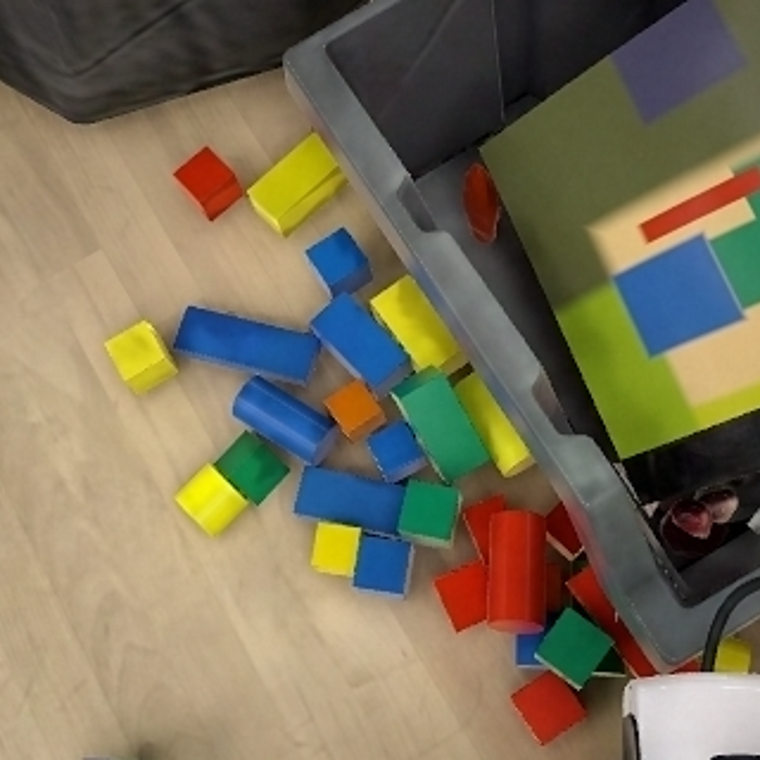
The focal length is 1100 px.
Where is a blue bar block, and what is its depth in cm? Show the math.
Position in the image: (374, 352)
Opposite edges: (342, 365), (382, 325)
Apparent span = √((382 - 342)² + (365 - 325)²) = 57 px
Actual span ≈ 3.4 cm
Distance = focal length · actual span / apparent span = 1100 · 3.4 / 57 = 65.6 cm
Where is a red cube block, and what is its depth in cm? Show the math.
Position in the image: (561, 708)
Opposite edges: (525, 721), (572, 690)
Apparent span = √((572 - 525)² + (721 - 690)²) = 56 px
Actual span ≈ 3.0 cm
Distance = focal length · actual span / apparent span = 1100 · 3.0 / 56 = 58.9 cm
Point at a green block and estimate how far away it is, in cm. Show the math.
Position in the image: (264, 469)
Opposite edges: (230, 445), (274, 489)
Apparent span = √((274 - 230)² + (489 - 445)²) = 62 px
Actual span ≈ 3.8 cm
Distance = focal length · actual span / apparent span = 1100 · 3.8 / 62 = 67.4 cm
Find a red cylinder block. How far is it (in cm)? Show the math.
Position in the image: (509, 571)
Opposite edges: (516, 511), (516, 634)
Apparent span = 634 - 511 = 123 px
Actual span ≈ 6.4 cm
Distance = focal length · actual span / apparent span = 1100 · 6.4 / 123 = 57.2 cm
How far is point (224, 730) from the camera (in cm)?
62.7
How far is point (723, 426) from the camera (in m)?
0.494
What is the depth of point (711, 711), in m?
0.367
